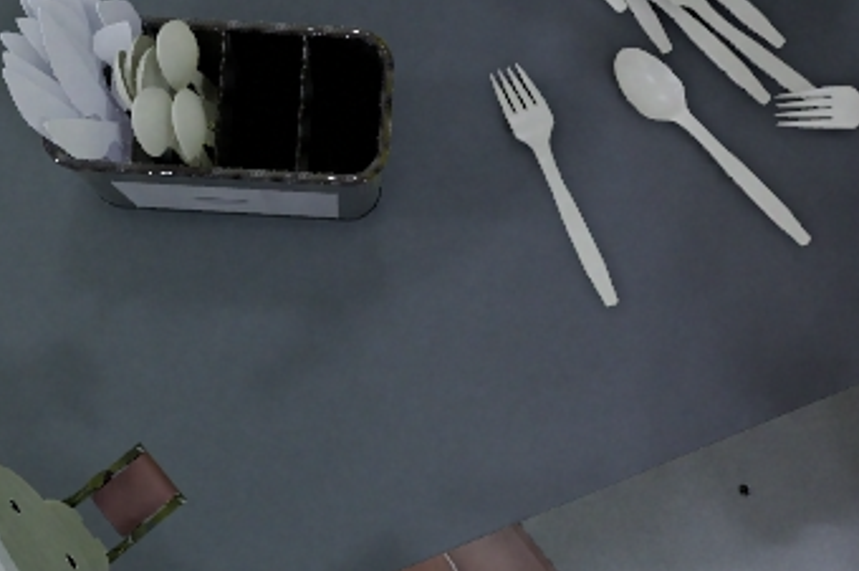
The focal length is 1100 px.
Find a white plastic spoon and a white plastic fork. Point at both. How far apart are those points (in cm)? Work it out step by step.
White plastic spoon: pixel (668, 104), depth ≈ 71.0 cm
White plastic fork: pixel (751, 84), depth ≈ 71.0 cm
Gap across the image ≈ 5.5 cm
Depth gap = 71.0 − 71.0 = 0.0 cm
Straight-line distance = √(gap across the image² + depth gap²) = √(5.5² + 0.0²) = 5.5 cm
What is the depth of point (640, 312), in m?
0.70
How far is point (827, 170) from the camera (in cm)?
70.8
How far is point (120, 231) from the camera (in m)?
0.71
